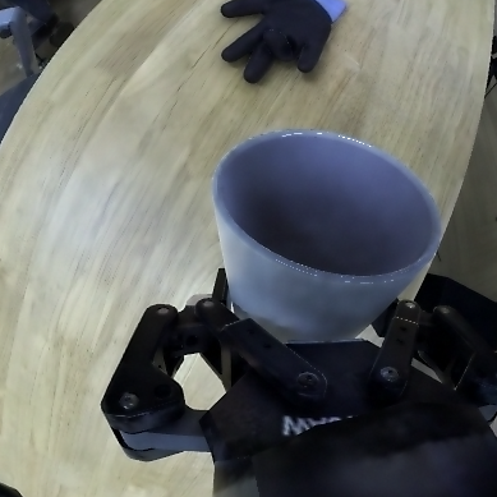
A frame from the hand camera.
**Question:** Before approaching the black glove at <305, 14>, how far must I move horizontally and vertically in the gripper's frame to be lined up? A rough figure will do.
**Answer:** right 0.03 m, up 0.24 m

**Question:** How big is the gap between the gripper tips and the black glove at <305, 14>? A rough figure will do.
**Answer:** approximately 0.30 m

